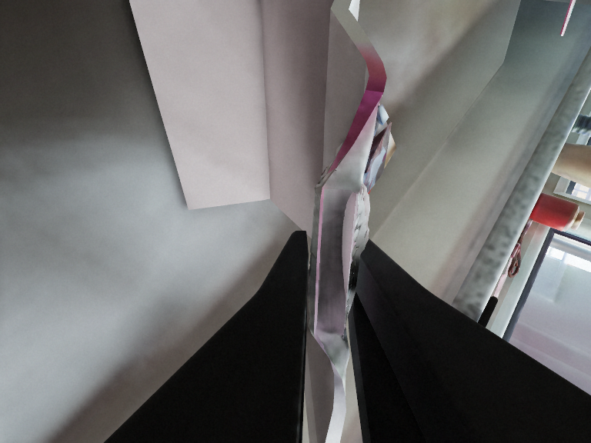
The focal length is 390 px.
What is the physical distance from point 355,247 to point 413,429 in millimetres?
36

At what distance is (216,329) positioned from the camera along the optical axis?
325 millimetres

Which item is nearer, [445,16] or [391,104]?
[391,104]

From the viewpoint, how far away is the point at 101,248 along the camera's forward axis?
204 mm

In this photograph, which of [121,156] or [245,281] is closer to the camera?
[121,156]

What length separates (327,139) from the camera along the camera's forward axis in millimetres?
98

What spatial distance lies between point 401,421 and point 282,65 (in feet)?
0.495

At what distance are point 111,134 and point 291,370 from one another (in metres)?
0.176

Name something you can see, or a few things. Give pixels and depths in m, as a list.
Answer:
- brown cord (515, 256): 0.598 m
- small red jar (550, 211): 0.634 m

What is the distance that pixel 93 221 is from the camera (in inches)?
7.64

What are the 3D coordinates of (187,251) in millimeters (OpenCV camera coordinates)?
(-72, 20, 259)

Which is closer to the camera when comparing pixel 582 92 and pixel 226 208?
pixel 226 208

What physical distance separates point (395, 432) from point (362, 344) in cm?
1.7

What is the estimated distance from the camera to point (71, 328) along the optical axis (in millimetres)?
209

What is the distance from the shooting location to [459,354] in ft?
0.148

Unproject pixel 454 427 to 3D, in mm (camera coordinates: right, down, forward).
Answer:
(15, 20, 37)

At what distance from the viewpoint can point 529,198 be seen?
1.842 feet

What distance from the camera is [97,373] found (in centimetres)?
23.6
